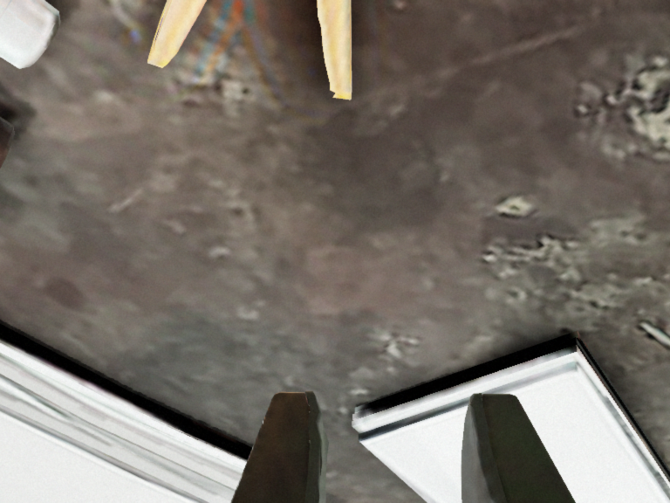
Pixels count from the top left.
The depth of the surface at (561,368) minus the depth of the orange clip near (334,54) comes out to 0.06 metres.
The surface at (71,479) is at a depth of 0.23 metres.
The Euclidean distance from the orange clip near (334,54) to the surface at (447,462) measures 0.12 metres.
